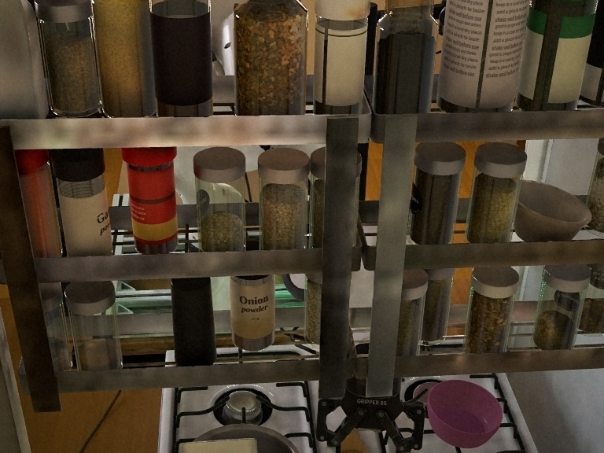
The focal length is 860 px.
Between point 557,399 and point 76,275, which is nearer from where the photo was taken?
point 76,275

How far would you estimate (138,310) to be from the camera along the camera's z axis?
1721mm

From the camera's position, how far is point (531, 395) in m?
1.646

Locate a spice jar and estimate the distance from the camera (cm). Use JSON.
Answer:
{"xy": [222, 234], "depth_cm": 72.7}

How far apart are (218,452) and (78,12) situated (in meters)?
0.444

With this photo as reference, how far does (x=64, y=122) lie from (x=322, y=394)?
1.156ft

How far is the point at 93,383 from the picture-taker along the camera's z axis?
790 millimetres

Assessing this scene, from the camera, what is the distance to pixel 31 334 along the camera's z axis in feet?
2.458

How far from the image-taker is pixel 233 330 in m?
0.829

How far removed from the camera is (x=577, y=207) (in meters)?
0.796

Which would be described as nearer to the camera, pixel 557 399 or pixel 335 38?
pixel 335 38

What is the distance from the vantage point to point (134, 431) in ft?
8.737

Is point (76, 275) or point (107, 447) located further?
point (107, 447)

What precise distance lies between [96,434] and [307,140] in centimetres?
219.1

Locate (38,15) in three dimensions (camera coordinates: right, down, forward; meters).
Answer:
(-0.202, -0.161, 0.656)

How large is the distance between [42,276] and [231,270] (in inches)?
6.24

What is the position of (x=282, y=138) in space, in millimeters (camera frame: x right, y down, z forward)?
(-15, -69, 676)

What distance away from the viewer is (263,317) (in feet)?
2.665
